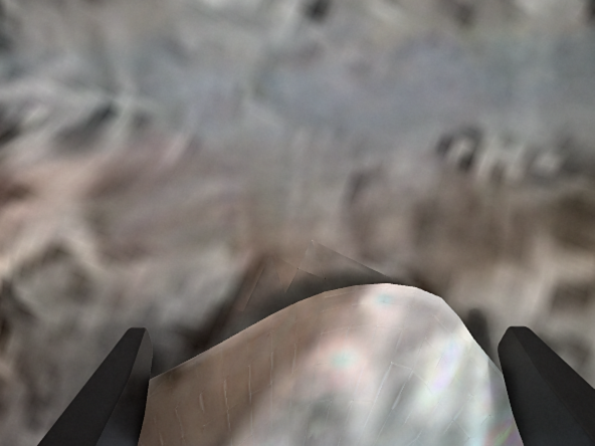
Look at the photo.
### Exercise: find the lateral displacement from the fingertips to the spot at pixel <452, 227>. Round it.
4 centimeters right or so.

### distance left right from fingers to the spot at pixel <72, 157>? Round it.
7 centimeters left.

